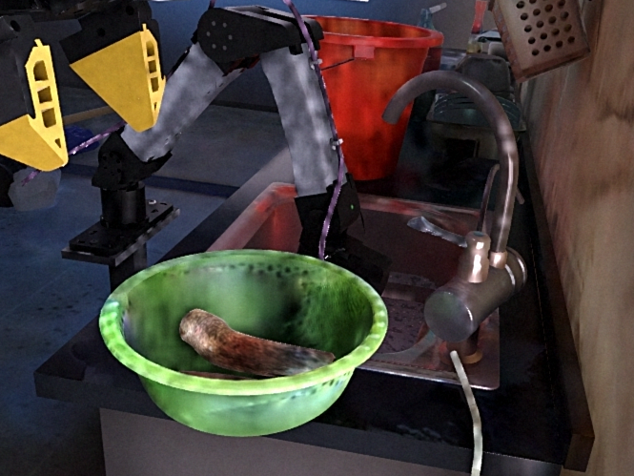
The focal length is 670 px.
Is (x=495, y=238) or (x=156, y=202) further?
(x=156, y=202)

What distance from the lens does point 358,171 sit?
133.3 cm

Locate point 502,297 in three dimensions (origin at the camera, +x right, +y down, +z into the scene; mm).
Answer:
(215, 68, 754)

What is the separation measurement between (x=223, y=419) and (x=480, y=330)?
0.379 metres

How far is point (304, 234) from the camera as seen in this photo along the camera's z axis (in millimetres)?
864

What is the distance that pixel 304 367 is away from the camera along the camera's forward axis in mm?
684

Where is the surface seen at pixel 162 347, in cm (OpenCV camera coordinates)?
(-16.3, 11.7, 72.6)

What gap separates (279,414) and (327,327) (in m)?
0.178

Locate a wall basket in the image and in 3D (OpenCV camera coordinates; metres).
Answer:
[522, 56], at (0.277, -0.243, 0.884)

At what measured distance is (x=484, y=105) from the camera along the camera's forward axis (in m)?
0.725

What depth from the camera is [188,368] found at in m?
0.723

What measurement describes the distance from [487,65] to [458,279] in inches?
42.24

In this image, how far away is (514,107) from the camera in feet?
5.015

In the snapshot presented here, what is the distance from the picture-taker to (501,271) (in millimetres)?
762

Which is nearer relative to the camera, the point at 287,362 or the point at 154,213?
the point at 287,362

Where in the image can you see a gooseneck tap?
(454, 322)

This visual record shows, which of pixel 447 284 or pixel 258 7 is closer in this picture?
pixel 447 284

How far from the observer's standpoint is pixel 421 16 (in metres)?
1.799

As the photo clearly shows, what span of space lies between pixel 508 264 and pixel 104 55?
50.8 cm

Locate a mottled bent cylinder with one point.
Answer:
(261, 361)
